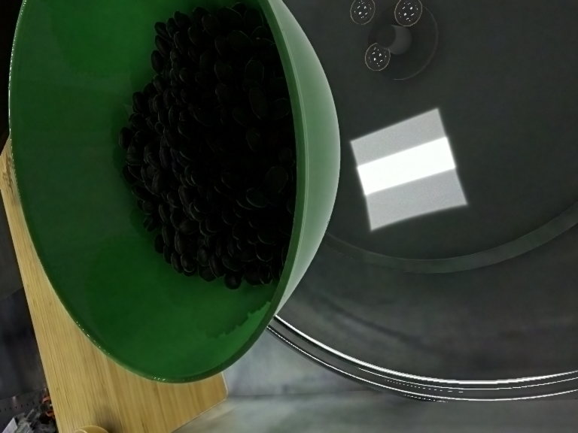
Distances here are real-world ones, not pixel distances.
Q: Estimate the distance that separates the point at column 259, row 304 and the point at column 184, row 387. A rough figure will do. Use a full sentence.
A: The straight-line distance between the point at column 259, row 304 and the point at column 184, row 387 is 24 cm.
Q: Between the point at column 20, row 166 and the point at column 53, row 334, how far is it? A rough figure will do. Use a full sentence.
A: The segment joining the point at column 53, row 334 and the point at column 20, row 166 has a length of 38 cm.
Q: Is it the case that the point at column 94, row 101 is closer to the camera than the point at column 259, row 304? Write 1 for yes and 0 for no.
A: 0
Q: Find the depth of the point at column 20, row 166. A rough figure will do. Use a full sentence.
A: The distance from the camera to the point at column 20, row 166 comes out to 21 cm.
Q: Distance from camera: which is greater, the point at column 53, row 334 or the point at column 306, row 98? Use a full sentence.
A: As for the point at column 53, row 334 and the point at column 306, row 98, the farther away is the point at column 53, row 334.
Q: farther from camera: the point at column 184, row 387 or the point at column 238, row 295? Use a full sentence.
A: Of the point at column 184, row 387 and the point at column 238, row 295, the more distant from the viewpoint is the point at column 184, row 387.
Q: Quick check: how far is the point at column 306, row 98 from the point at column 94, row 101? A rough figure will do. Use a full sentence.
A: The vector from the point at column 306, row 98 to the point at column 94, row 101 has a length of 14 cm.
